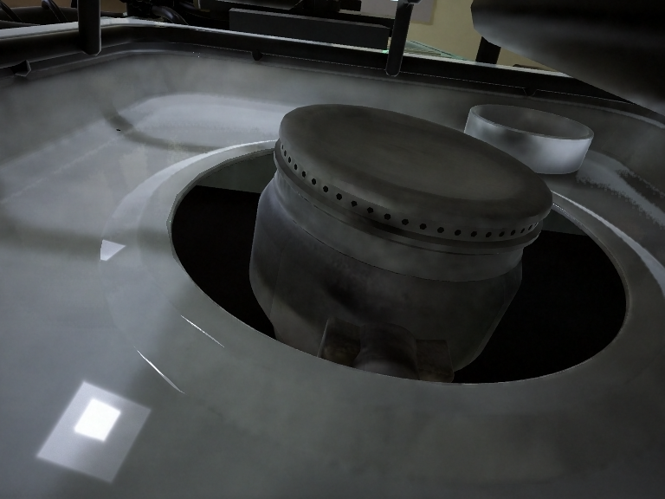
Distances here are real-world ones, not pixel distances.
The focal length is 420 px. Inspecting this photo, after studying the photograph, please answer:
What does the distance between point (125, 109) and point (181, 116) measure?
19 millimetres

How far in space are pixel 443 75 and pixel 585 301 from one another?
0.116 meters

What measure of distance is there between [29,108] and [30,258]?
67 millimetres

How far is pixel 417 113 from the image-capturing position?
0.614 ft

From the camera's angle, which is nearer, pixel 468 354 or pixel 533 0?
pixel 533 0

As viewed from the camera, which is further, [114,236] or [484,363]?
[484,363]

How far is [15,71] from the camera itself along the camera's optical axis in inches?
4.86

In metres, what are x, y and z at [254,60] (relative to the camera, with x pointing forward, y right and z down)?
(0.195, -0.036, -0.087)

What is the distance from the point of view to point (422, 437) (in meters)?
0.053

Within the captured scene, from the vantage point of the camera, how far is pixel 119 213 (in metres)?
0.093

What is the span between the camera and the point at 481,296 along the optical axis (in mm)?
81

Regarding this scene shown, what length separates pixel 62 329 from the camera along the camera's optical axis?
0.207 ft

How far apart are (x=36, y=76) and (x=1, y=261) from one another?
3.26 inches

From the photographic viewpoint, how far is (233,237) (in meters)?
0.197

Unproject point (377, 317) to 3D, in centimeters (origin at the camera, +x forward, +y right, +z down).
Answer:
(7.8, 0.8, 1.3)

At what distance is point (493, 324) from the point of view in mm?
90

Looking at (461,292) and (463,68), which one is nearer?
(461,292)
